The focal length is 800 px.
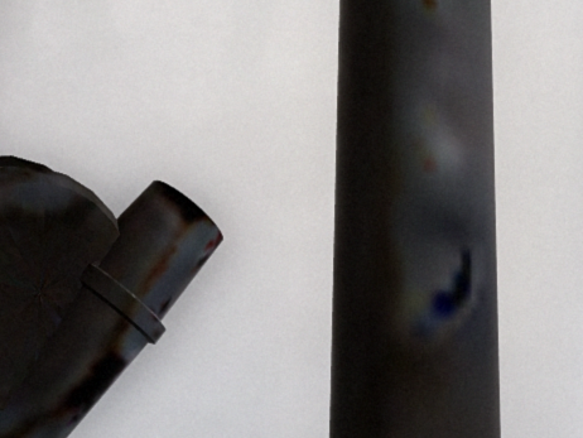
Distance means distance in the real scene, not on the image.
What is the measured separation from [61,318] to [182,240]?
2.2 cm

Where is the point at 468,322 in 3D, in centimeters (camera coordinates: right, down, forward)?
(1.9, 1.1, 8.3)

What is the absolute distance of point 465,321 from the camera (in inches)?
3.26

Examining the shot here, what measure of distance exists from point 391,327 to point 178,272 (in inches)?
2.43

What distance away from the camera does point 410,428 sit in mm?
79

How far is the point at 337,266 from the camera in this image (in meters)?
0.09

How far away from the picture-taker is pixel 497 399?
8.5 cm

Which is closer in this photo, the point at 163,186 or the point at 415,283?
the point at 415,283

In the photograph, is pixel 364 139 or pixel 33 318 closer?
pixel 364 139

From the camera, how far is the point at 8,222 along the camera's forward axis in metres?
0.12

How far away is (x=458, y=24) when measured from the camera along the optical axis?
0.297 feet

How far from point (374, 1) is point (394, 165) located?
0.065 ft

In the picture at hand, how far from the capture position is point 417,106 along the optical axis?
0.285ft

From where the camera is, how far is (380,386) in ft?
0.27

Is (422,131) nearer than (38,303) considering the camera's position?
Yes

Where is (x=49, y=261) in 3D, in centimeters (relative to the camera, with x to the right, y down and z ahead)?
(-3.5, 0.7, 12.7)

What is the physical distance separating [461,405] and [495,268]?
0.67 inches
